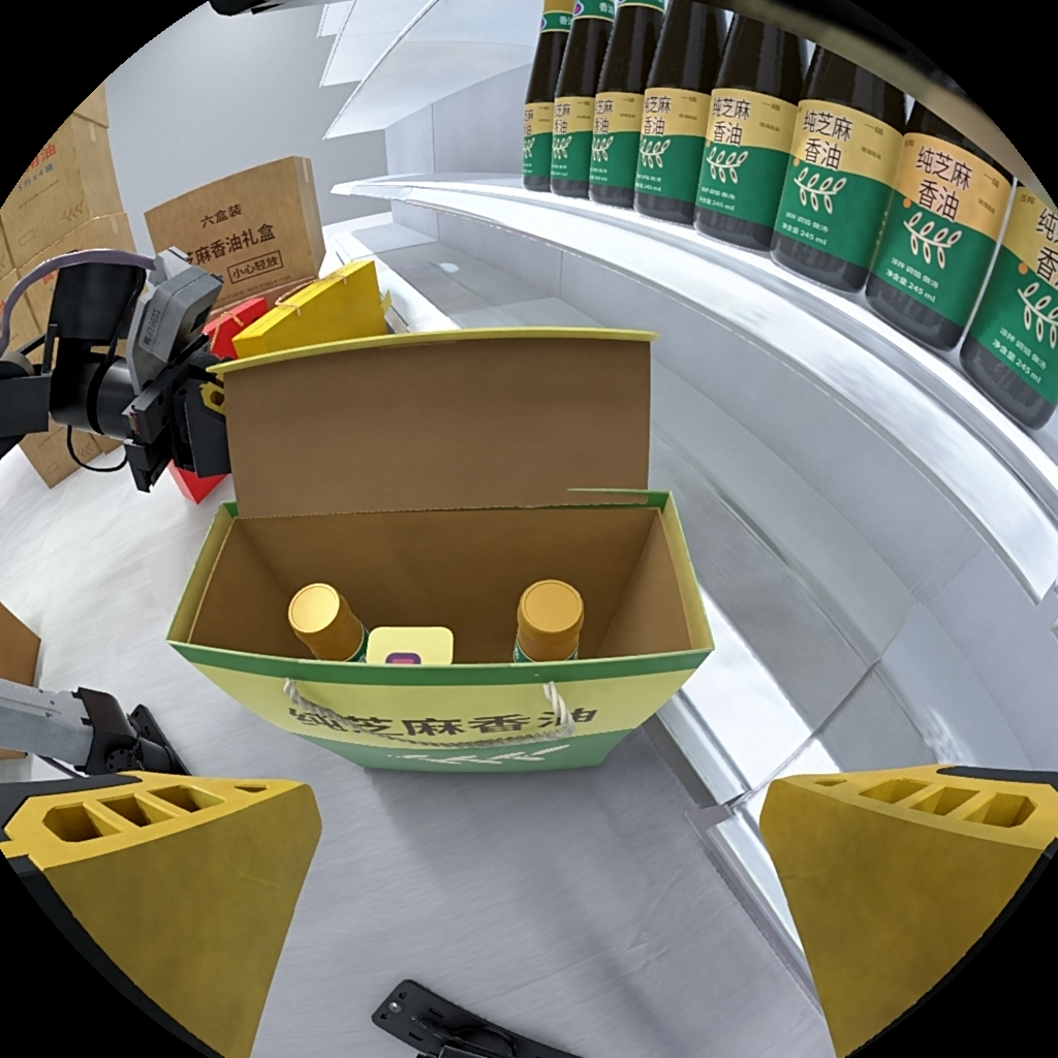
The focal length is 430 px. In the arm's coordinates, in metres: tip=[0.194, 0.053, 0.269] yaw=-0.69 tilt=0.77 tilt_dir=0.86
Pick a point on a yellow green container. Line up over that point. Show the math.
Yellow green container: at (583, 719)
Where the gripper would land: (525, 828)
Offset right in the image ≈ 0.032 m
Offset up in the image ≈ 0.063 m
Image right, in the arm's axes = (cos(yaw), sin(yaw)) = (cos(-0.69), sin(-0.69)) = (0.771, -0.637)
Image up, in the arm's axes = (-sin(yaw), cos(yaw)) = (0.637, 0.771)
Move = offset right * image right + offset up * image up = 0.032 * (0.771, -0.637) + 0.063 * (0.637, 0.771) = (0.065, 0.028) m
New position = tip + move = (0.194, 0.053) + (0.065, 0.028) = (0.259, 0.081) m
Distance to move = sqrt(0.065^2 + 0.028^2) = 0.071 m
Lined up already (within 0.02 m)? 0.071 >= 0.02, so no
